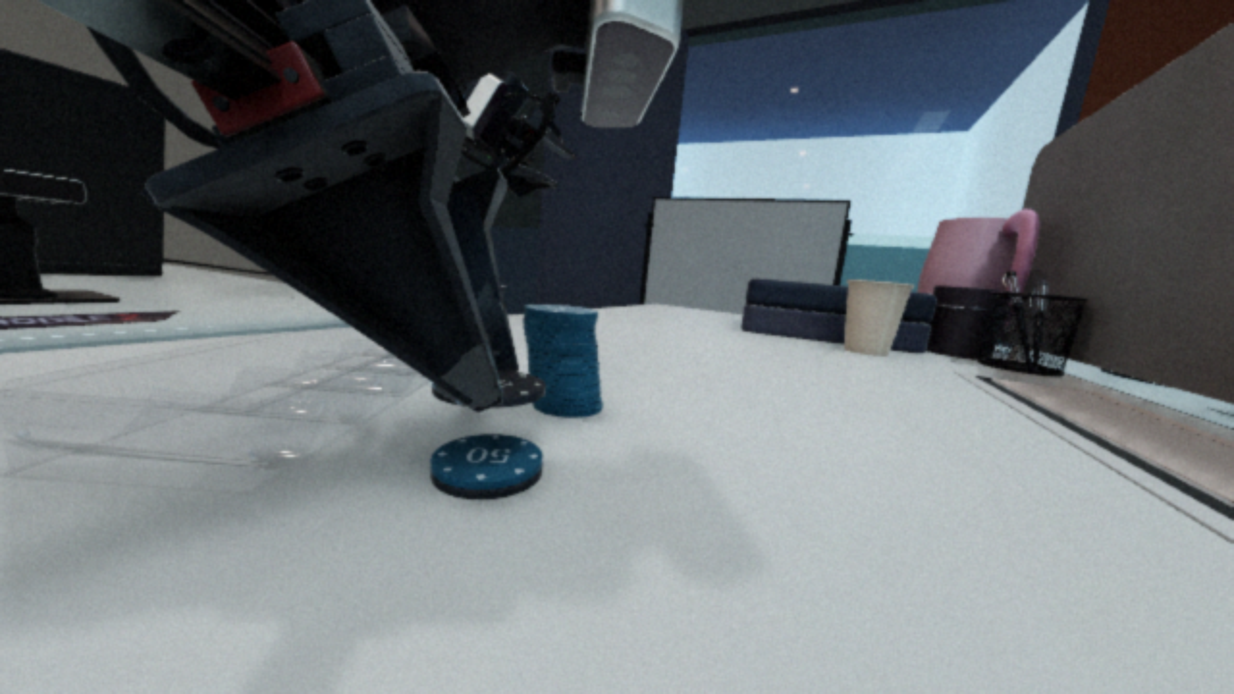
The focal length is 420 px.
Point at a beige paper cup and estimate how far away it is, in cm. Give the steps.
Pixel: (872, 322)
Opposite edges: (874, 356), (880, 281)
Apparent size = sqrt((880 - 874)^2 + (356 - 281)^2) = 75 px
Physical size ≈ 9.5 cm
Distance = focal length * physical size / apparent size = 420 * 9.5 / 75 = 53.2 cm
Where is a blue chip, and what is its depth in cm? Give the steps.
Pixel: (500, 465)
Opposite edges: (430, 461), (541, 461)
Apparent size = 541 - 430 = 111 px
Physical size ≈ 3.7 cm
Distance = focal length * physical size / apparent size = 420 * 3.7 / 111 = 14.0 cm
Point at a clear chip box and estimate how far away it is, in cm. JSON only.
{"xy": [187, 425], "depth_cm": 12.0}
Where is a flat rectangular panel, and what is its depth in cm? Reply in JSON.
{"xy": [1107, 417], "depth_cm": 32.0}
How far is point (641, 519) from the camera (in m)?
0.13
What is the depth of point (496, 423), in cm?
19.9
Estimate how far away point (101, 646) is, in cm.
7.6
